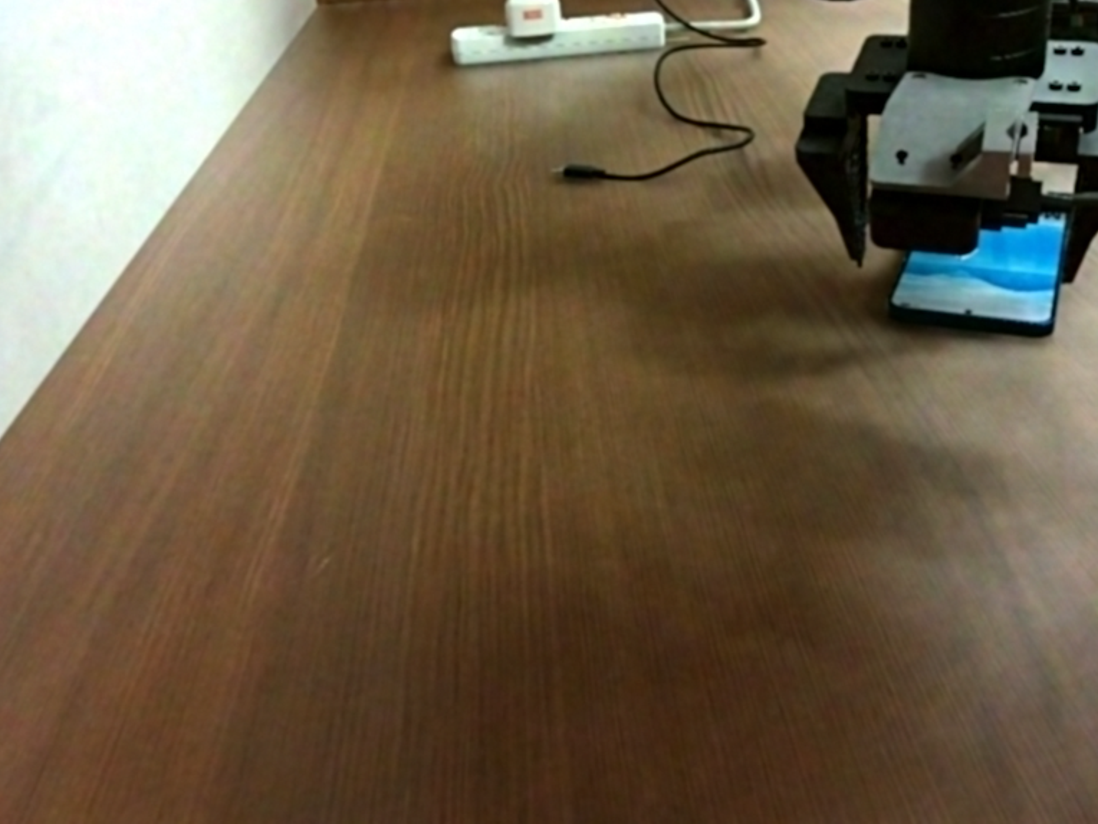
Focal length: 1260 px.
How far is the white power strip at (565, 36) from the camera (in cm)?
118.9
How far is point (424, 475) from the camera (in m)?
0.513
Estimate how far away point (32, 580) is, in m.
0.466
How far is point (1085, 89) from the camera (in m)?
0.510
